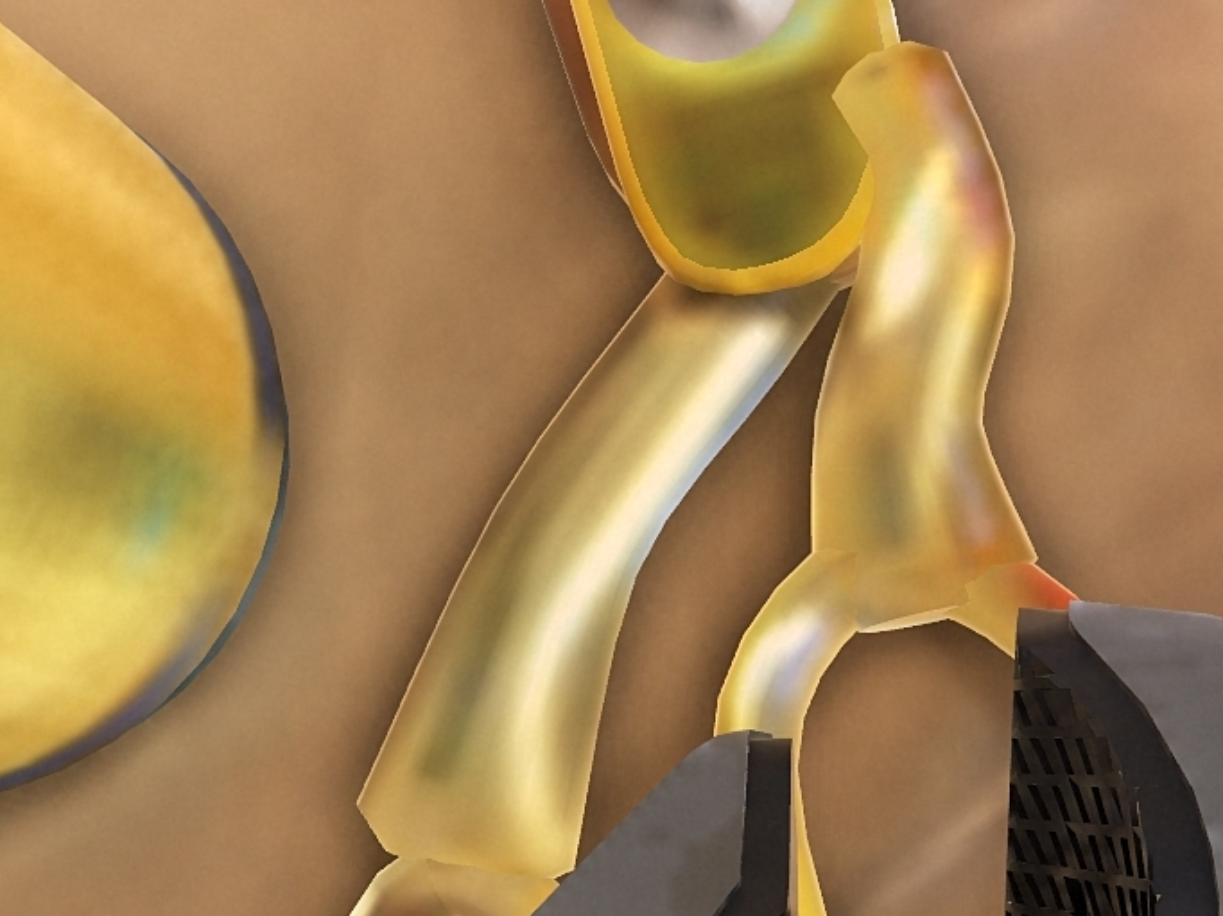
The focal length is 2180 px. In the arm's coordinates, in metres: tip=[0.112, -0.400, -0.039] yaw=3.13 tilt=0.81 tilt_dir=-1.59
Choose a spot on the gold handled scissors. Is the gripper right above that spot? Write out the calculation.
Gold handled scissors: at (768, 174)
Going straight down, the gripper lands at: (909, 774)
Gap right in the picture: about -0.009 m
Gap up in the picture: about 0.039 m
Picture right, in the arm's axes = (cos(yaw), sin(yaw)) = (cos(3.13), sin(3.13)) = (-1.000, 0.012)
Picture up, in the arm's axes = (-sin(yaw), cos(yaw)) = (-0.012, -1.000)
Move = gap right * picture right + gap up * picture up = -0.009 * (-1.000, 0.012) + 0.039 * (-0.012, -1.000) = (0.009, -0.039) m
New position = tip + move = (0.112, -0.400) + (0.009, -0.039) = (0.121, -0.439) m
Length of the move = sqrt(0.009^2 + (-0.039)^2) = 0.040 m
Lined up (within 0.02 m)? 0.040 >= 0.02, so no
